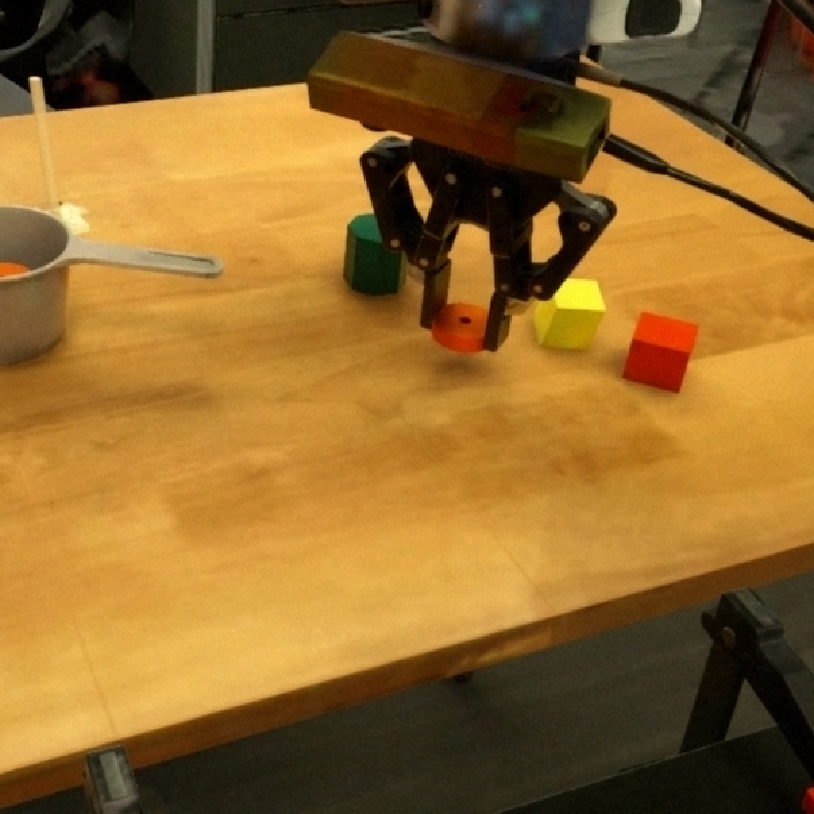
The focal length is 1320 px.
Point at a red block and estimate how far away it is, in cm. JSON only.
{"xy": [664, 370], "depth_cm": 73.2}
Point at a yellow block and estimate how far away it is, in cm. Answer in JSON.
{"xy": [578, 304], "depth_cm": 76.1}
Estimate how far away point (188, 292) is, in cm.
81.0
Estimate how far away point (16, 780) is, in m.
0.508
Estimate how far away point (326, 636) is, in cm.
56.9
